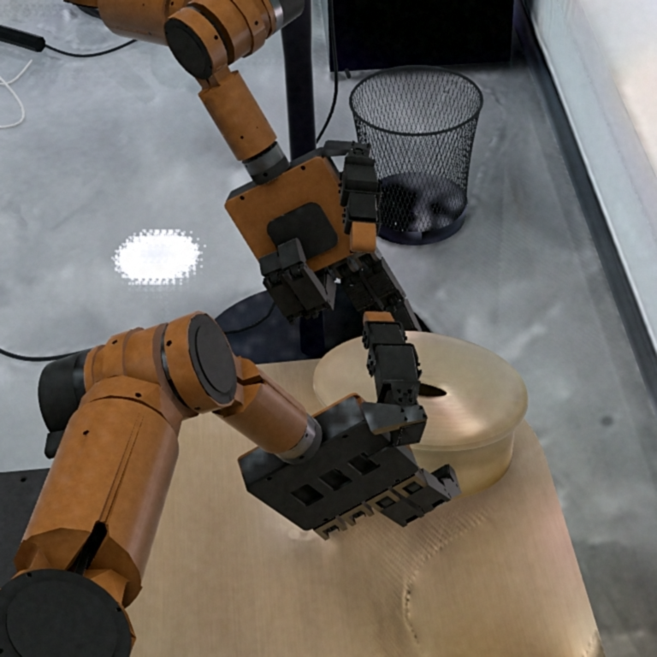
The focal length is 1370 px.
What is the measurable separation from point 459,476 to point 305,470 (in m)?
0.266

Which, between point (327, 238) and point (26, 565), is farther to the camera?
point (327, 238)

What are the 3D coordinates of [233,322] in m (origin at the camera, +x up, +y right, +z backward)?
(0.010, -0.167, -2.399)

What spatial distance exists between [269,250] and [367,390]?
20.5cm

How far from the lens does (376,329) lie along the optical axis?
126.0 centimetres

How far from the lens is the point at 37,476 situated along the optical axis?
1615 millimetres

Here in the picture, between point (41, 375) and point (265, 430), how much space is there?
0.604 ft

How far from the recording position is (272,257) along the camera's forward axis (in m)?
1.502

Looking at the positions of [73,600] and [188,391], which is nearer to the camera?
[73,600]

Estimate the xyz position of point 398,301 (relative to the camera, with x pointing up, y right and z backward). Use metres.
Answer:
(0.031, 0.079, -1.555)

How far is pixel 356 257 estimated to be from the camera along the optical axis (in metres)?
1.528

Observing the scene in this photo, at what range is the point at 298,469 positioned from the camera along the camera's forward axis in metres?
1.190

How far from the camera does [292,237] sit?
151.3 cm

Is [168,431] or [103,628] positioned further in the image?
[168,431]

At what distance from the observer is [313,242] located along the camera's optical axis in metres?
1.513

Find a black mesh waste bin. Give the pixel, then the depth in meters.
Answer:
(405, 218), 2.662 meters

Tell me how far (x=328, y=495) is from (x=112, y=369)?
286 millimetres

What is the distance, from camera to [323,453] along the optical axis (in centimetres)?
118.3
